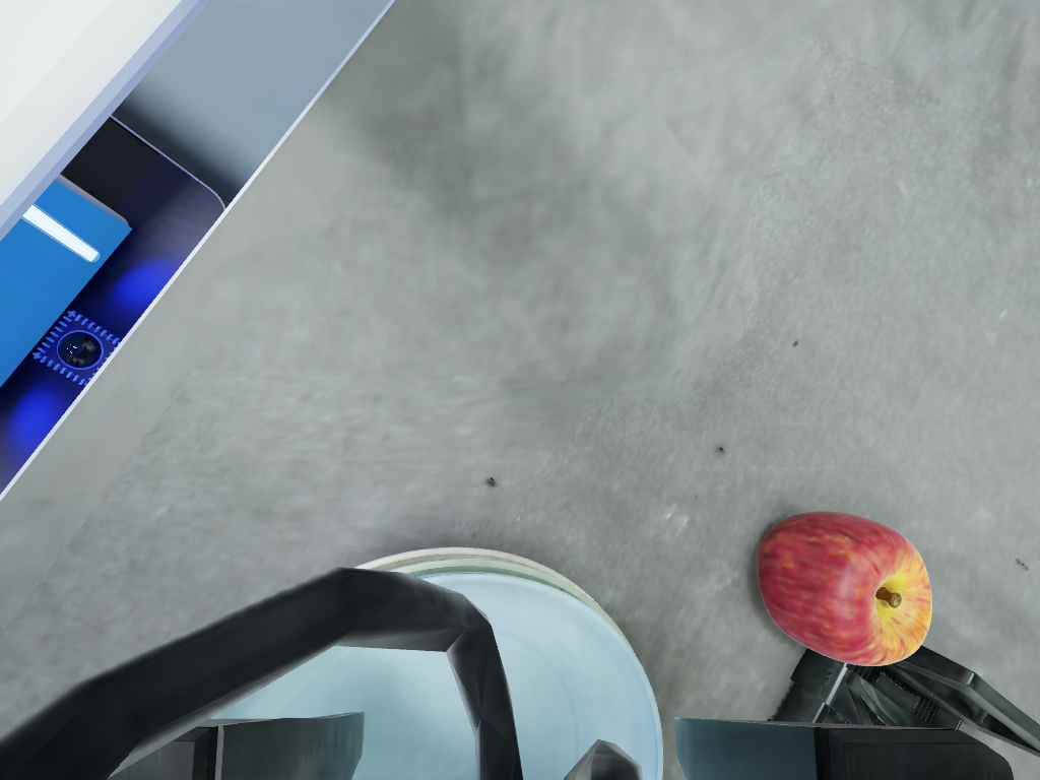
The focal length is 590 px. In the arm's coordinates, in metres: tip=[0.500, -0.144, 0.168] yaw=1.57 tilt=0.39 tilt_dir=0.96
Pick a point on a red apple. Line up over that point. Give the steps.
Red apple: at (842, 616)
Where the gripper would land: (462, 618)
Offset right in the picture ~ 0.162 m
Offset up in the picture ~ -0.009 m
Picture right, in the arm's axes = (cos(yaw), sin(yaw)) = (cos(1.57), sin(1.57)) = (0.001, 1.000)
Picture up, in the arm's axes = (-sin(yaw), cos(yaw)) = (-1.000, 0.001)
Move = offset right * picture right + offset up * picture up = 0.162 * (0.001, 1.000) + (-0.009) * (-1.000, 0.001) = (0.009, 0.162) m
Goal = tip + move = (0.500, -0.144) + (0.009, 0.162) = (0.509, 0.018) m
Distance to move = sqrt(0.009**2 + 0.162**2) = 0.162 m
Lined up already (within 0.02 m)? 0.162 >= 0.02, so no
